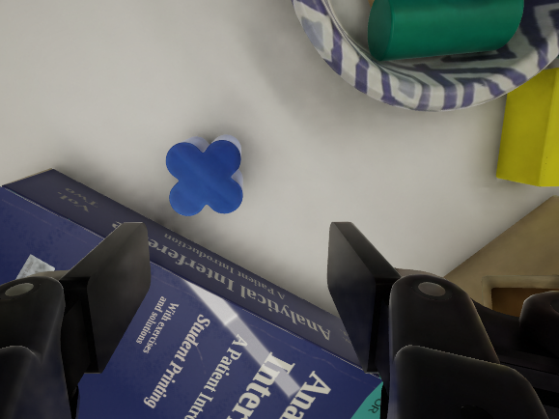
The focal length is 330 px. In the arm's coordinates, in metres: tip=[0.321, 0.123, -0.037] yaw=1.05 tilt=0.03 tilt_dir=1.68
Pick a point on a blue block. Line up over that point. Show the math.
Blue block: pixel (222, 161)
Spot straight below the gripper: (239, 201)
Offset right in the picture: about -0.007 m
Offset up in the picture: about 0.019 m
Picture right, in the arm's axes = (cos(yaw), sin(yaw)) = (cos(1.05), sin(1.05)) = (0.498, 0.867)
Picture up, in the arm's axes = (-sin(yaw), cos(yaw)) = (-0.867, 0.498)
Move = offset right * picture right + offset up * picture up = -0.007 * (0.498, 0.867) + 0.019 * (-0.867, 0.498) = (-0.020, 0.003) m
Goal = tip + move = (0.321, 0.123) + (-0.020, 0.003) = (0.301, 0.126) m
Length of the move = sqrt((-0.020)^2 + 0.003^2) = 0.02022 m
Lined up before the move (within 0.02 m)? 0.02022 >= 0.02, so no
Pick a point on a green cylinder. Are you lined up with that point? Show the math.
Green cylinder: pixel (465, 24)
Spot straight below the gripper: (239, 201)
Offset right in the picture: about 0.102 m
Offset up in the picture: about 0.081 m
Picture right, in the arm's axes = (cos(yaw), sin(yaw)) = (cos(1.05), sin(1.05)) = (0.498, 0.867)
Picture up, in the arm's axes = (-sin(yaw), cos(yaw)) = (-0.867, 0.498)
Move = offset right * picture right + offset up * picture up = 0.102 * (0.498, 0.867) + 0.081 * (-0.867, 0.498) = (-0.019, 0.129) m
Goal = tip + move = (0.321, 0.123) + (-0.019, 0.129) = (0.302, 0.252) m
Length of the move = sqrt((-0.019)^2 + 0.129^2) = 0.130 m
Lined up (within 0.02 m)? 0.130 >= 0.02, so no
